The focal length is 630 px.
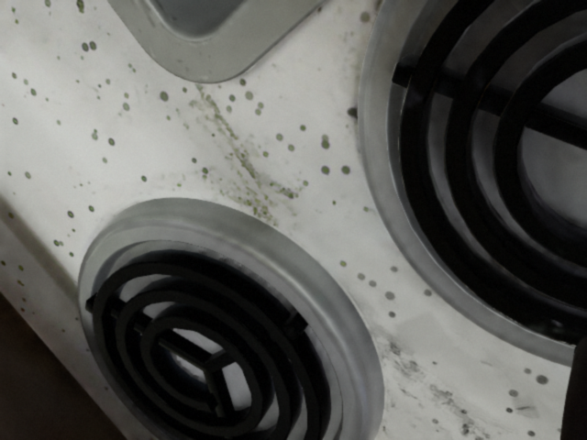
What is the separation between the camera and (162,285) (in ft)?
0.761

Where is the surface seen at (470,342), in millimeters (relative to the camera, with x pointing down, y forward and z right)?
(39, 201, 56)

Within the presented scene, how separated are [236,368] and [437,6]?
15.6 centimetres

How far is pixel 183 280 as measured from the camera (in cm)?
23.1

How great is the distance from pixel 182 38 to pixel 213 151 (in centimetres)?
3.8

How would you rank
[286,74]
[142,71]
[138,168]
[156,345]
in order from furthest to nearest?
[156,345] → [138,168] → [142,71] → [286,74]

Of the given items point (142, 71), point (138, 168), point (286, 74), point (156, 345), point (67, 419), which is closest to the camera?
point (286, 74)

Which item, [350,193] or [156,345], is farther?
[156,345]

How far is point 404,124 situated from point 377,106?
0.040 feet

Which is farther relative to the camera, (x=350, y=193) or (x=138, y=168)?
(x=138, y=168)

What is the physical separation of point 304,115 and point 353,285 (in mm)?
59

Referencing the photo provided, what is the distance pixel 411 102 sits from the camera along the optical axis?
0.504ft

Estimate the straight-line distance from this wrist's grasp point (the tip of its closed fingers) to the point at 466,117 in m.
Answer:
0.096

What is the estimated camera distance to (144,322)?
0.833ft

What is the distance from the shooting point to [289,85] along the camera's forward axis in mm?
188

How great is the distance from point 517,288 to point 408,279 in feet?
0.124

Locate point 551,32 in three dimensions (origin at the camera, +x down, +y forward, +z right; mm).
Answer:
(-43, 145, 59)

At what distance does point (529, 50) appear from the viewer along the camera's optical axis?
149 mm

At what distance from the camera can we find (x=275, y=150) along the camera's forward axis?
0.658ft

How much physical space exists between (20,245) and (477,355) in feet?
0.666

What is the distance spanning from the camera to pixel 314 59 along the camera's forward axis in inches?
7.10

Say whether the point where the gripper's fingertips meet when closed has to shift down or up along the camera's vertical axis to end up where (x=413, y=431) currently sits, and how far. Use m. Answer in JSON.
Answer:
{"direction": "down", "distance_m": 0.059}

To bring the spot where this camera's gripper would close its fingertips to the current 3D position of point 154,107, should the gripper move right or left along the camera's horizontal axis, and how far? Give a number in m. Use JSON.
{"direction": "left", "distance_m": 0.042}

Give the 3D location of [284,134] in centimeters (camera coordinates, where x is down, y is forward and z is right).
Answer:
(-2.6, 19.6, -0.3)

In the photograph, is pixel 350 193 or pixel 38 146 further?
pixel 38 146

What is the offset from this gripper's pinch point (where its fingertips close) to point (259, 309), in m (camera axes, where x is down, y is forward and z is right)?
(0.013, 0.137, -0.007)

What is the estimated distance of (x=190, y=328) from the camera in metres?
0.232
